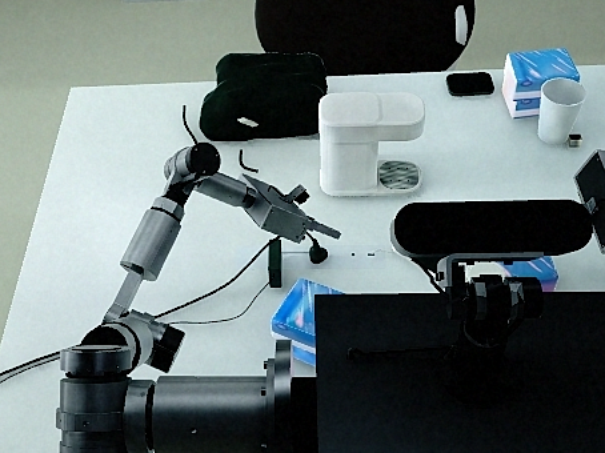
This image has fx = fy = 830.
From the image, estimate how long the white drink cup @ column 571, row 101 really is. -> 0.14 meters.
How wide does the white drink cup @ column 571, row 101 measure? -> 0.08 meters.
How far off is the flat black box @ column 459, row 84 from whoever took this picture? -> 1.92 meters.
